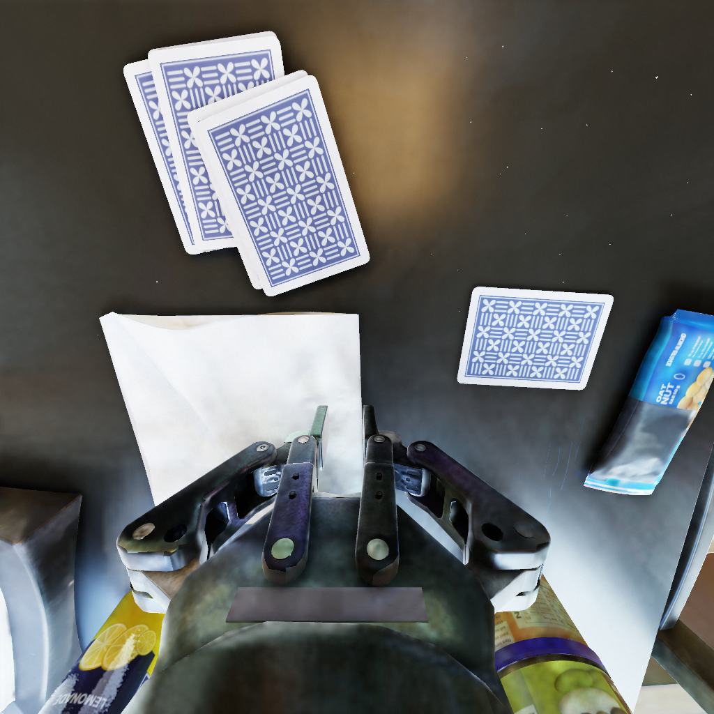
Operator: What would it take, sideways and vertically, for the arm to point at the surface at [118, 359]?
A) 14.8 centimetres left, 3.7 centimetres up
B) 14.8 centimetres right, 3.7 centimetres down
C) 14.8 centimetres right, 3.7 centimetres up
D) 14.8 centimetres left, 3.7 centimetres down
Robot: A
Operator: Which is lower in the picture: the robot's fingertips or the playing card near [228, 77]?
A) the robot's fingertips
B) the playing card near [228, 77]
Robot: A
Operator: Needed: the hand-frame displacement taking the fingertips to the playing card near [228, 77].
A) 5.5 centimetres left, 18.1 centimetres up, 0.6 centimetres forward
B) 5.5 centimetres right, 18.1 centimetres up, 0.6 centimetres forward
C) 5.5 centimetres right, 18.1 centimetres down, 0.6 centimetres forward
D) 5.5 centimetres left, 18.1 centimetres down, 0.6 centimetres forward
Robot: A
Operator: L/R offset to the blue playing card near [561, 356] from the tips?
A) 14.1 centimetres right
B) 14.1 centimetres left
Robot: A
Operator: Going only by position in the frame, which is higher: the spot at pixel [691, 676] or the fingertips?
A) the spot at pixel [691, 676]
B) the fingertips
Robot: B
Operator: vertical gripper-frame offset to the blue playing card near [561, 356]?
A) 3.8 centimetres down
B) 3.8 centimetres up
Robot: B
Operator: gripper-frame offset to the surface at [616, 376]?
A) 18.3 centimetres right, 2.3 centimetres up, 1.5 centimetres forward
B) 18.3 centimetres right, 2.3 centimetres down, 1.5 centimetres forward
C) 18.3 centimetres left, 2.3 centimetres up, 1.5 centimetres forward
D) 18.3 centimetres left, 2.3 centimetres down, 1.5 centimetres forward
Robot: A
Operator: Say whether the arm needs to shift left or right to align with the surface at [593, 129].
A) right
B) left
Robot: A
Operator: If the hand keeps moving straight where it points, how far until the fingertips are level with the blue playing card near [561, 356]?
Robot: 1.3 centimetres
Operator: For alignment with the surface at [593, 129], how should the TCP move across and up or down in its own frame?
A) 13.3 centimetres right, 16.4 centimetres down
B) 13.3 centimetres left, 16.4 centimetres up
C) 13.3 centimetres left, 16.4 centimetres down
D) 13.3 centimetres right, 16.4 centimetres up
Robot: D
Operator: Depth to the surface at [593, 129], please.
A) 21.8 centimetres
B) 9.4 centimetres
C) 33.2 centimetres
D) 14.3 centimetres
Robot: D
